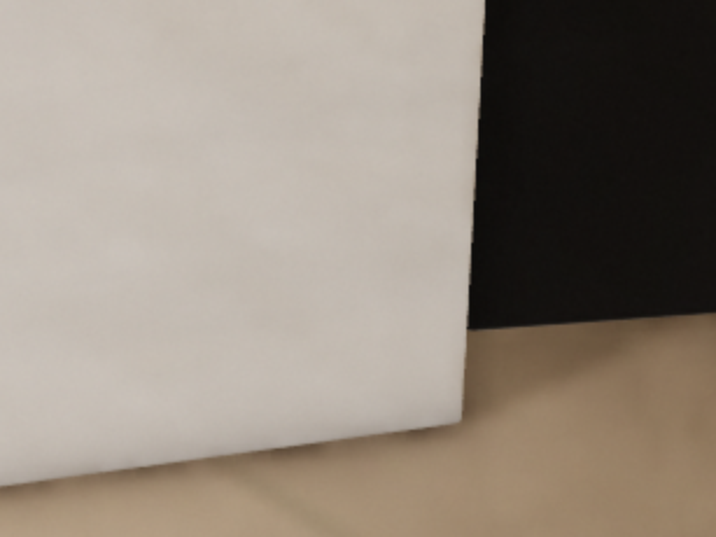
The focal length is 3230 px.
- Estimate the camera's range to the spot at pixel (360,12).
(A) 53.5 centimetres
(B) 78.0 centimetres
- B
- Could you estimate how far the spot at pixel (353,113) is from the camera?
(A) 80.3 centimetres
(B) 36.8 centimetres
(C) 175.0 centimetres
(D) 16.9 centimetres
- A
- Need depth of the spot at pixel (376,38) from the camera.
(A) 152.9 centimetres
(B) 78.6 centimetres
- B
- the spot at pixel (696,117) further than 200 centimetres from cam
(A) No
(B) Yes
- A
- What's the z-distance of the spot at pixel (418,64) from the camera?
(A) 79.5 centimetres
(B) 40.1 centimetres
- A
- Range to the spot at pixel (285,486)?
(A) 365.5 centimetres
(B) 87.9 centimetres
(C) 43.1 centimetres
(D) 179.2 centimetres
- B
